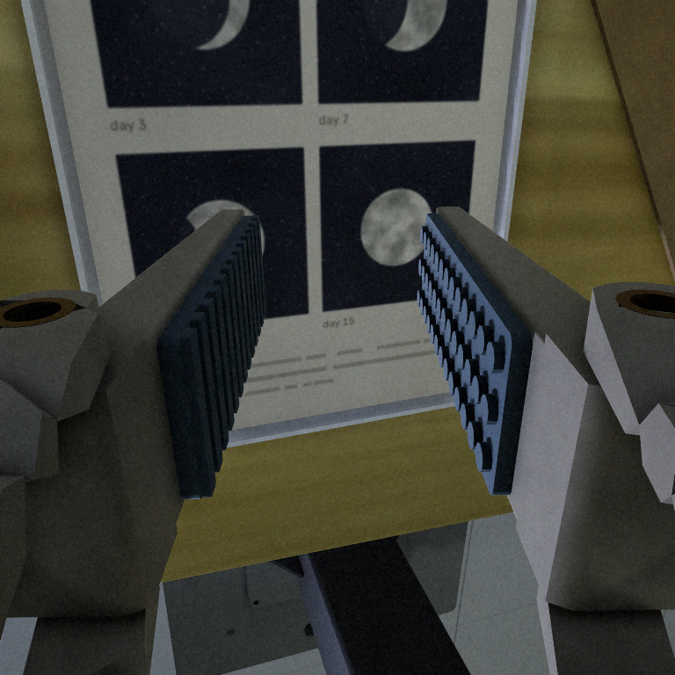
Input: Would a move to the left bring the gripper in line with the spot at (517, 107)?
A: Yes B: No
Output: B
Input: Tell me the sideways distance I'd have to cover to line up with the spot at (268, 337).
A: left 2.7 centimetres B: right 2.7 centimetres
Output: A
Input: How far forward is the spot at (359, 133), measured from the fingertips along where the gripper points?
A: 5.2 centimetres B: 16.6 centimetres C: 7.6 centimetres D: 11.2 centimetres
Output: D
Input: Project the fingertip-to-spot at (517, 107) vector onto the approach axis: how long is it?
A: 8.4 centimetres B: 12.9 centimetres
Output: B
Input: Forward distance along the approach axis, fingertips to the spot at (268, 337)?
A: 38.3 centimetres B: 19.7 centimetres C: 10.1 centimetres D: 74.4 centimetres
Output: C
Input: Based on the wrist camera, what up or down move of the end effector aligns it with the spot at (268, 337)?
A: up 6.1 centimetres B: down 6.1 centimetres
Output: B
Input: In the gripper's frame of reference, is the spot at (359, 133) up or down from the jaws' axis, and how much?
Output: Up 1.4 centimetres
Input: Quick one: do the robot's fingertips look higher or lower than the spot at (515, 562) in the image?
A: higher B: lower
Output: A
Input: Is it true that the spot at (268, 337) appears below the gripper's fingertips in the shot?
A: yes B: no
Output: A
